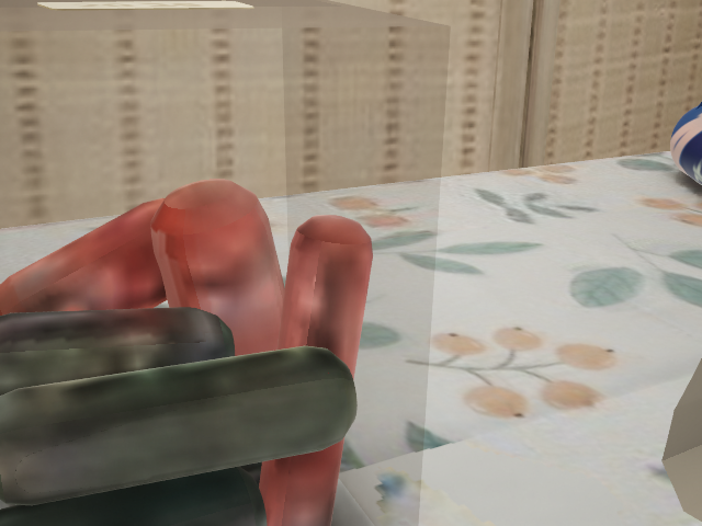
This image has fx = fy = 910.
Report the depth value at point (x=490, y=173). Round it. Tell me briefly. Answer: 51 centimetres.
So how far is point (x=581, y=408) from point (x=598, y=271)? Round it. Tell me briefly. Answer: About 12 centimetres, straight-line.
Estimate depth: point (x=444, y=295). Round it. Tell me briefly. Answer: Close to 34 centimetres.
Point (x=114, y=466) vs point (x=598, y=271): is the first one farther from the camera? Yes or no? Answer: no
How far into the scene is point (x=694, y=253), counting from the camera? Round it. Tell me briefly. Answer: It's 40 centimetres away.
